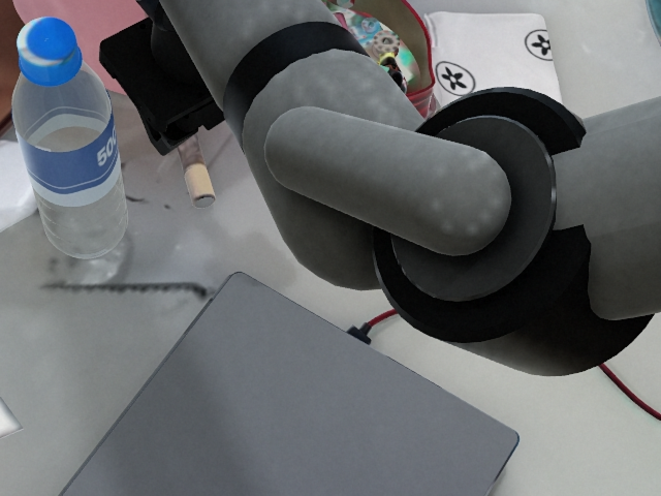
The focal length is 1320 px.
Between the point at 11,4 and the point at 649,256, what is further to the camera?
the point at 11,4

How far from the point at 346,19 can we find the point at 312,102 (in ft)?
1.50

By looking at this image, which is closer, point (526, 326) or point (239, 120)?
point (526, 326)

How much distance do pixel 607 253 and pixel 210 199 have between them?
0.50 metres

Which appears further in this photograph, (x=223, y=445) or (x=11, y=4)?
(x=11, y=4)

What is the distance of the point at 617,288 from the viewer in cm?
41.2

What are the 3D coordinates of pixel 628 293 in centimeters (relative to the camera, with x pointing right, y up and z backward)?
(9.3, -1.4, -41.3)

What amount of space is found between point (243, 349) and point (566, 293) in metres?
0.42

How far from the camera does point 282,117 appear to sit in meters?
0.48

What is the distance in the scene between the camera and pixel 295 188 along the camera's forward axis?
0.47 meters

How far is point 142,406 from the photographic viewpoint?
78.5 cm

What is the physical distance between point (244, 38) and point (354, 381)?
0.32 metres

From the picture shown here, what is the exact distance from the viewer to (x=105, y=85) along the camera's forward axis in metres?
0.92

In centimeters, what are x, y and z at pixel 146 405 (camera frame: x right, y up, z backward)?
(-10.9, -9.4, -78.5)

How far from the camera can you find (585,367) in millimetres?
456

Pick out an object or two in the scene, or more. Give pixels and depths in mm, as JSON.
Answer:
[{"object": "slim cylinder", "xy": [191, 146], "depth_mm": 888}, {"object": "red cable", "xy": [612, 377], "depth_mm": 835}, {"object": "water bottle", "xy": [76, 185], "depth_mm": 763}]

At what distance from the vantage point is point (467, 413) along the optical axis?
2.579ft

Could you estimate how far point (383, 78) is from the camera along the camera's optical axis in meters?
0.51
